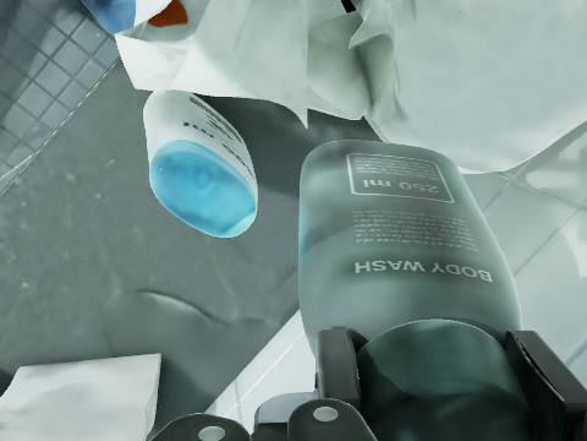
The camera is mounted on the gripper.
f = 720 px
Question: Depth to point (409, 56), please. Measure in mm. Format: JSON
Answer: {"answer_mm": 300}

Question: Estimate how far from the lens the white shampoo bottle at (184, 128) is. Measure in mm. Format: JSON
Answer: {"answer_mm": 317}

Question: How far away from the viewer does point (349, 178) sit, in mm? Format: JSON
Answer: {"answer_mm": 221}

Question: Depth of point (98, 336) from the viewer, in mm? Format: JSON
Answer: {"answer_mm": 513}

